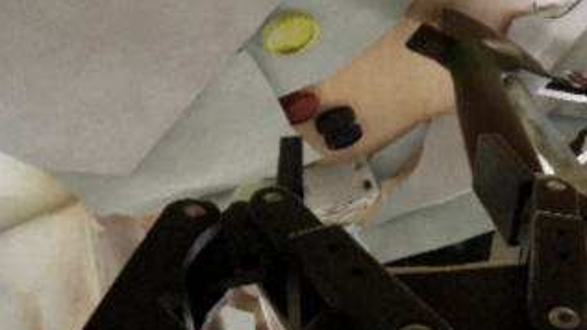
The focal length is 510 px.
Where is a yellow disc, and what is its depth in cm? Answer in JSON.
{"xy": [282, 30], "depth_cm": 27.4}
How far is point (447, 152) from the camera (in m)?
0.451
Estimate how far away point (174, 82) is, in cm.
24.2
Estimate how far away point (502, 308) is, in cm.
8.6
